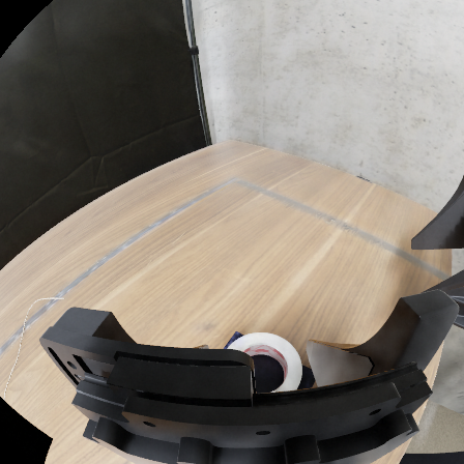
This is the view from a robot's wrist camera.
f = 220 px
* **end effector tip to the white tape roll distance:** 2.3 centimetres
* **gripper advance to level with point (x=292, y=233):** 21.3 centimetres
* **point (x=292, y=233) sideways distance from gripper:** 6.3 centimetres right
